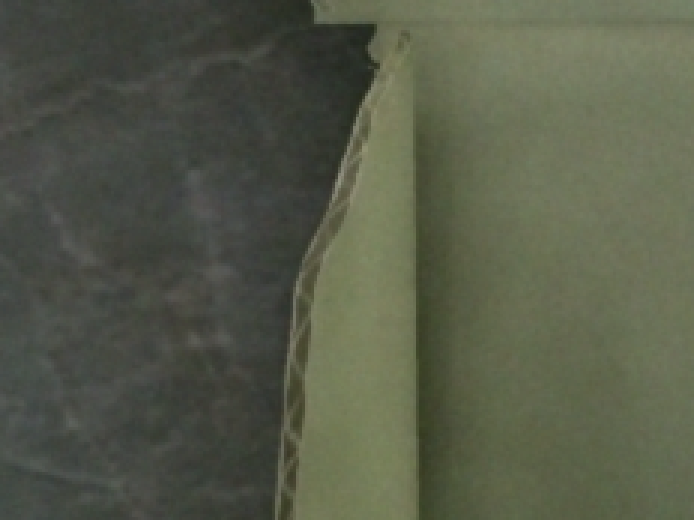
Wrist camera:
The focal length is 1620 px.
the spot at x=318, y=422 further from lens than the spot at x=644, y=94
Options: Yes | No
No
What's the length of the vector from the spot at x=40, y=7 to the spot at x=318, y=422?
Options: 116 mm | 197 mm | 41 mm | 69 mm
69 mm
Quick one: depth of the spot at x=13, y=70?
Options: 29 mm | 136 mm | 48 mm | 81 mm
136 mm
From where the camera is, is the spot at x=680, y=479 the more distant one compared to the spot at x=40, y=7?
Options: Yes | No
No
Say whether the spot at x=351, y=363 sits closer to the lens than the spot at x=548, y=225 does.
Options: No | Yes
Yes
